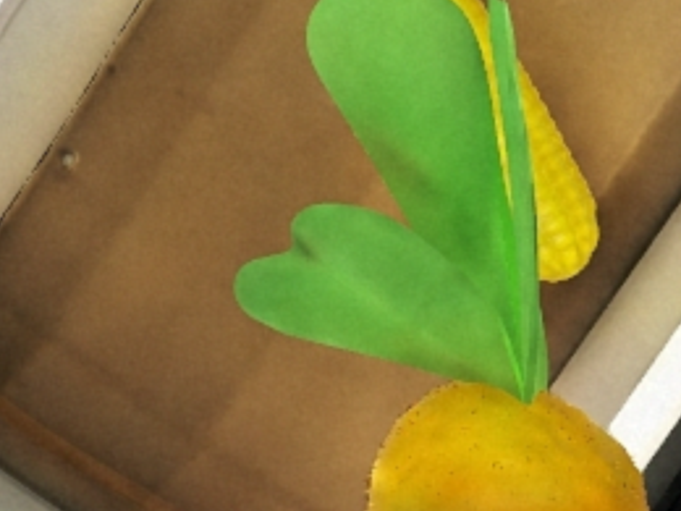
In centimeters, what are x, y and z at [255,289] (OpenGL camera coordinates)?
(-1.2, -0.5, -17.6)

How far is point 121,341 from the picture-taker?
1.152 feet

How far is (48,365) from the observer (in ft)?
1.16

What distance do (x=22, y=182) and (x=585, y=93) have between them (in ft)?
0.51

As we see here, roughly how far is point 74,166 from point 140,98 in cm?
2.7

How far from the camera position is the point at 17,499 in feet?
1.12

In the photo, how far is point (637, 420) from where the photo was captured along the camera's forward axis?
261 mm

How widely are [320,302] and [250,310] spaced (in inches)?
0.50

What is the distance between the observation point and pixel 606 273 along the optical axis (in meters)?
0.33

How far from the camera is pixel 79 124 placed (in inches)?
13.88

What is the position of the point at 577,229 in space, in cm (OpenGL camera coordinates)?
(5.8, 0.6, -30.5)

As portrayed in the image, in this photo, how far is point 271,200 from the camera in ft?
1.12

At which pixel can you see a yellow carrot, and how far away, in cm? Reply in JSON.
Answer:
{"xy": [464, 507], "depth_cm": 15.3}

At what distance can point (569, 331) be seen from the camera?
1.089ft

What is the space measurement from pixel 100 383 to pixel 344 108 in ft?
0.66
